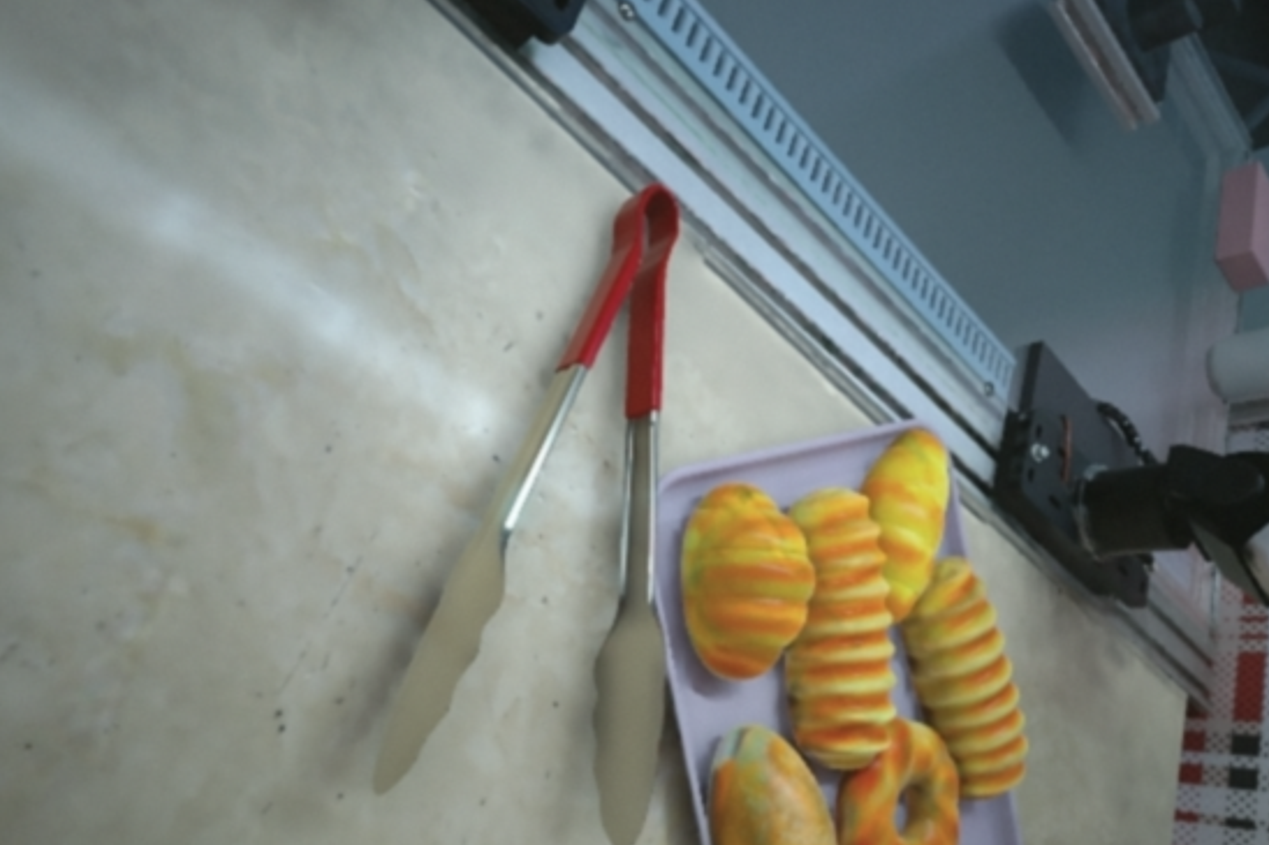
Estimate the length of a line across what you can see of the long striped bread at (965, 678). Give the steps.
Real size ≈ 5.9 cm
Endpoints: (914, 692), (1011, 666)
Size in the image = sqrt((1011 - 914)^2 + (692 - 666)^2) = 100 px
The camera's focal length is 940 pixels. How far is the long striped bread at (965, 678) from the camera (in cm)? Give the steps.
Distance = focal length * real size / size in the image = 940 * 5.9 / 100 = 55.5 cm
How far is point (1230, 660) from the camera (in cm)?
87.6
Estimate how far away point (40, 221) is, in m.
0.296
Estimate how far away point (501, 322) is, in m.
0.405
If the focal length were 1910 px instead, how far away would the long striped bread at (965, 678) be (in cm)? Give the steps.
Distance = focal length * real size / size in the image = 1910 * 5.9 / 100 = 112.7 cm
